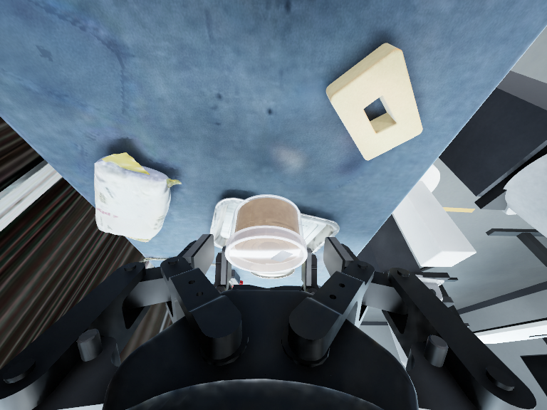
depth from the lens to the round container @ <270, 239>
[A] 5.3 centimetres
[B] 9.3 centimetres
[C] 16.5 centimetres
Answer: C
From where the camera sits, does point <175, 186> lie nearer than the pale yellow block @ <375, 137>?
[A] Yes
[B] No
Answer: B
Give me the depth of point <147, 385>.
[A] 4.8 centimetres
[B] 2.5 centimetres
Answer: A
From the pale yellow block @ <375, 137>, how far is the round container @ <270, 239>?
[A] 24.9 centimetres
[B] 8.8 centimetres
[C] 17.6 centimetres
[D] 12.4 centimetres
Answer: C
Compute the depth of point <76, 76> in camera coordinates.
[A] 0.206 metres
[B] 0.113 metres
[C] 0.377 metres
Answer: A
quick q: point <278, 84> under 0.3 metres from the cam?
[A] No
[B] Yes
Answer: B
